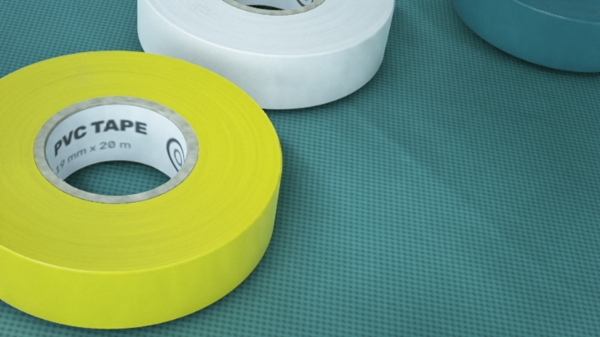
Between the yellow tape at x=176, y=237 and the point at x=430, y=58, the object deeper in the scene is the point at x=430, y=58.
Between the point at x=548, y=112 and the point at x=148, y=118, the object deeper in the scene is the point at x=548, y=112.
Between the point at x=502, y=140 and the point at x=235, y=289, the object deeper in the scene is the point at x=502, y=140.
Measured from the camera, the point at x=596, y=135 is 26.9 cm away.
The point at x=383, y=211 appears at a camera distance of 23.5 cm.
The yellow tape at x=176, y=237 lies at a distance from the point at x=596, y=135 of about 14.0 cm.
